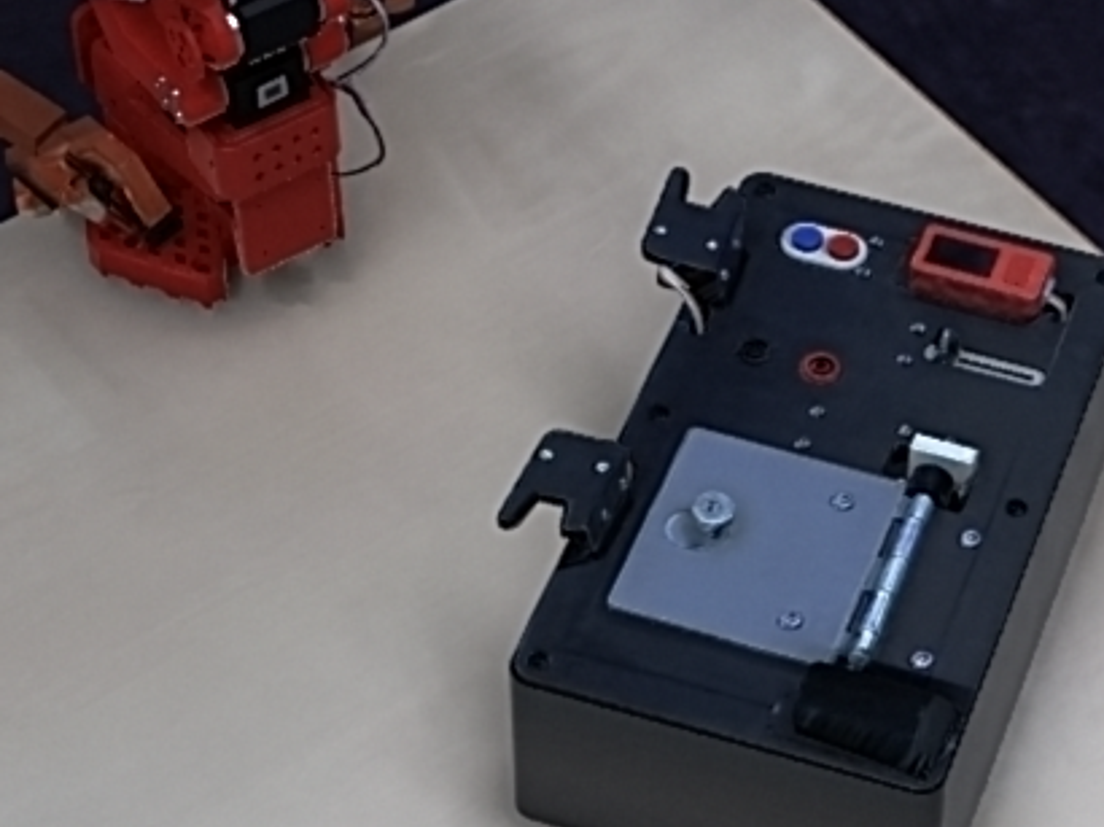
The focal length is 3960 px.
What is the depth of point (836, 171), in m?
1.61
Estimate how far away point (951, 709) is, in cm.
131.8
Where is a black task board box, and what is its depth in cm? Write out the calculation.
Position in the image: (792, 429)
Endpoints: (530, 456), (1052, 605)
Span in pixels = sqrt((1052 - 530)**2 + (605 - 456)**2) = 543 px
Physical span ~ 19.8 cm
Distance from the camera = focal length * physical span / span in pixels = 3960 * 19.8 / 543 = 144.4 cm
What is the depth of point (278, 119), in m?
1.47
